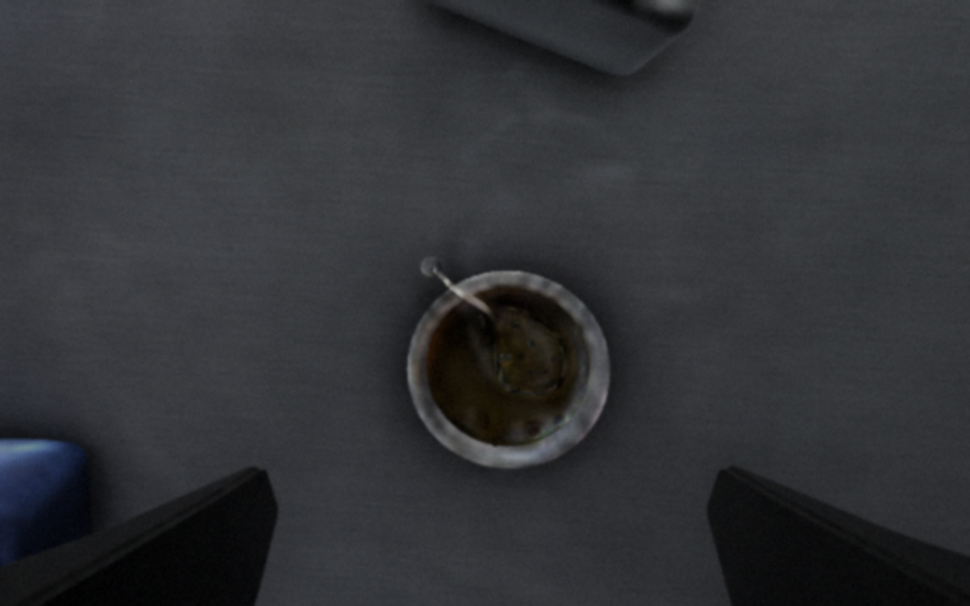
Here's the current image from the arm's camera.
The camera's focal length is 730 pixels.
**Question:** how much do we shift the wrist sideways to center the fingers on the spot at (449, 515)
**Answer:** Left: 1.0 cm.

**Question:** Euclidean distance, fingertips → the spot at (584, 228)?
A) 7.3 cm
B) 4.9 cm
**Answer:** A

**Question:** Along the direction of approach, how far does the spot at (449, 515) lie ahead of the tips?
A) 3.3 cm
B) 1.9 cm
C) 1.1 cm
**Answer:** A

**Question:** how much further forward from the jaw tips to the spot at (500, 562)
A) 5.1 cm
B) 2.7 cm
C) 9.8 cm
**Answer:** B

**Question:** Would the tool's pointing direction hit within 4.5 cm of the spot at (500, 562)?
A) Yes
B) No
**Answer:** B

